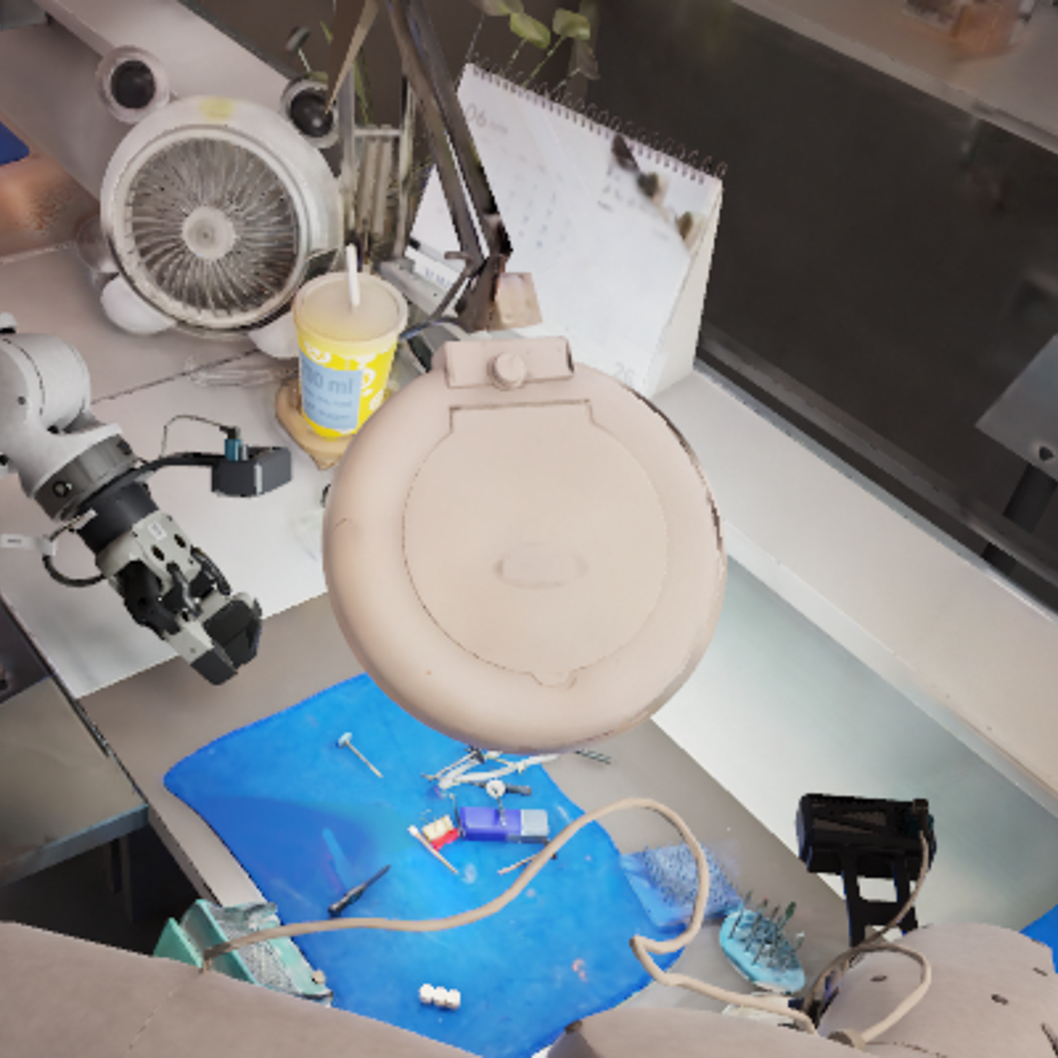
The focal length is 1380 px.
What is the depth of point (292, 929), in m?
0.338
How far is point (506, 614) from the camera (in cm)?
72.9
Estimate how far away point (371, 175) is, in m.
1.231
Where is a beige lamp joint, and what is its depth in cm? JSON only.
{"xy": [525, 302], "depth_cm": 80.3}
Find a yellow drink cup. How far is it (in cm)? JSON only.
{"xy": [355, 334], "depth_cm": 117.4}
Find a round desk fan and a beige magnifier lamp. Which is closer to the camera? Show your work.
Round desk fan: pixel (189, 194), depth ≈ 129.3 cm
Beige magnifier lamp: pixel (583, 525), depth ≈ 74.7 cm
Compare the depths: 74.7 < 129.3
Closer to the camera: beige magnifier lamp
